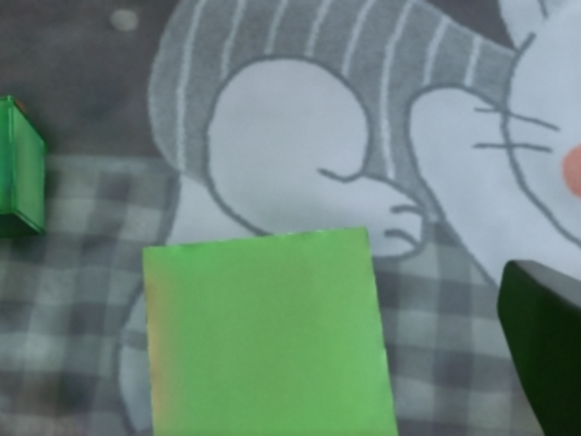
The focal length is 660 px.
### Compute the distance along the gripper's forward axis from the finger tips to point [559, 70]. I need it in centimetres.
11.0cm.

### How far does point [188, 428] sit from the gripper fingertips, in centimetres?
3.9cm.

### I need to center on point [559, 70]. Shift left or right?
Right.

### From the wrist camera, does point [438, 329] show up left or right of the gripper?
Right.

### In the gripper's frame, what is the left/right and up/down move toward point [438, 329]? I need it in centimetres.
5.5cm to the right, 4.9cm down.

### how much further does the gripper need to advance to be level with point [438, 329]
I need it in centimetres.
6.0cm.

